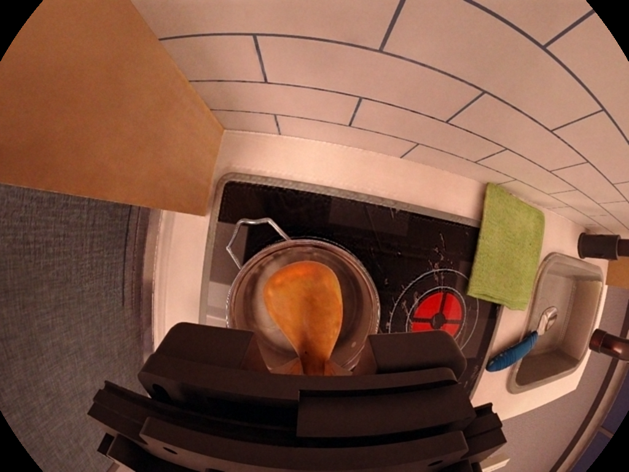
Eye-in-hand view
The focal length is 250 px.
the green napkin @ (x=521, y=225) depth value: 18.2 cm.
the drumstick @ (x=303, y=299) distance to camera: 13.0 cm.
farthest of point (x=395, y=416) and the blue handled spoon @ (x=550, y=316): The blue handled spoon @ (x=550, y=316).
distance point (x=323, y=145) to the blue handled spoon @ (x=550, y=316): 33.5 cm.
